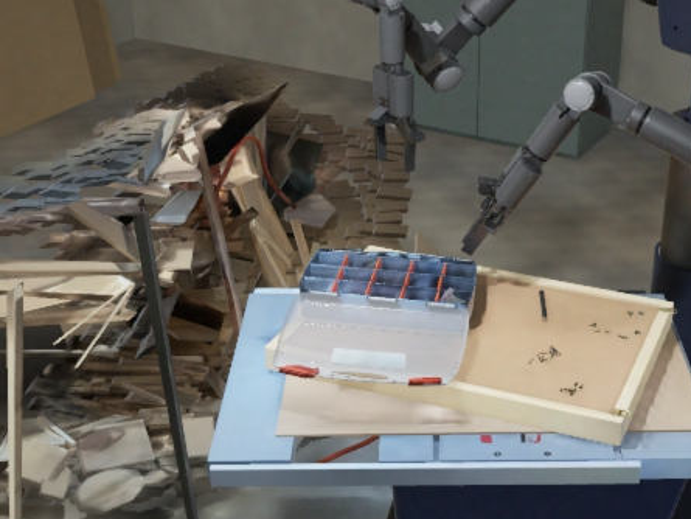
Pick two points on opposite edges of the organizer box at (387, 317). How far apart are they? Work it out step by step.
True span ≈ 29.6 cm
Opposite edges: (289, 310), (468, 324)
Span in the image = √((468 - 289)² + (324 - 310)²) = 180 px
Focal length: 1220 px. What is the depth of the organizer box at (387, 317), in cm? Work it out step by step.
Depth = focal length × true span / span in the image = 1220 × 29.6 / 180 = 200.6 cm
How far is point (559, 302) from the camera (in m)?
2.15
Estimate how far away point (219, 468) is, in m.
1.77
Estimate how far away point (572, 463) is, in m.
1.81
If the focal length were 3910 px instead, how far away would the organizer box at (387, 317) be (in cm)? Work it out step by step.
Depth = focal length × true span / span in the image = 3910 × 29.6 / 180 = 643.0 cm
